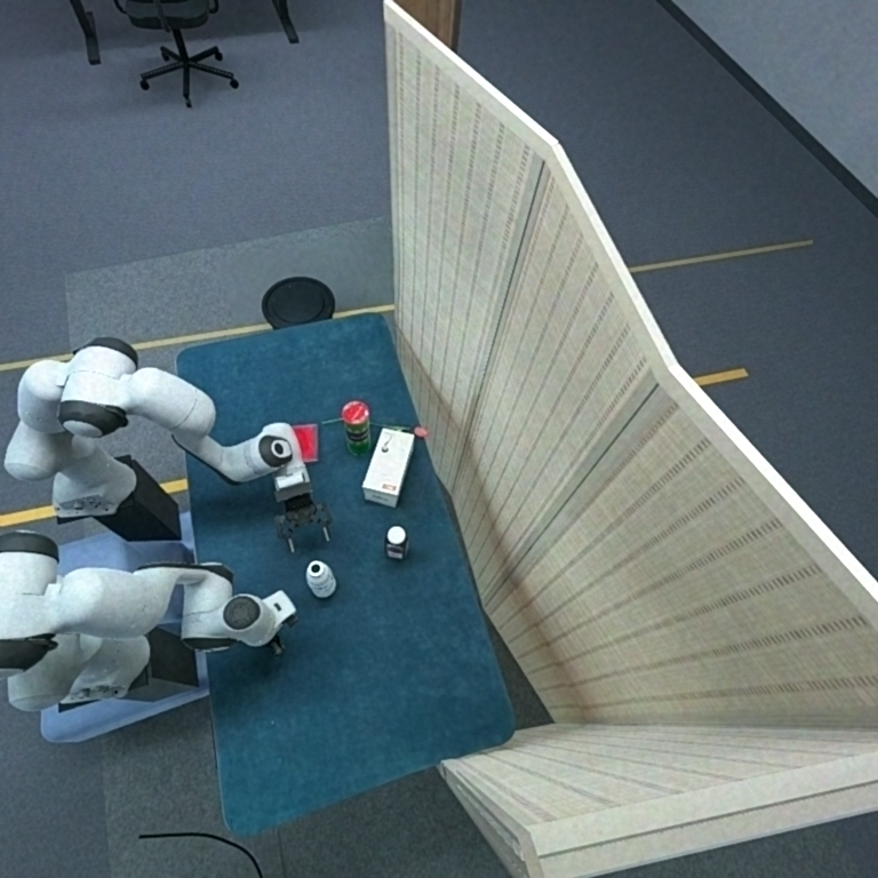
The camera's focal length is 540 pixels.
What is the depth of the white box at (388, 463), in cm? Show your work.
True size ≈ 21.9 cm
Endpoints: (377, 501), (398, 432)
Size in the image = √((398 − 377)² + (501 − 432)²) = 72 px
Distance = focal length × true size / size in the image = 540 × 21.9 / 72 = 164.2 cm
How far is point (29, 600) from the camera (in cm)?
80.8
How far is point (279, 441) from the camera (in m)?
1.37
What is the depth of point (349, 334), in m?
1.93
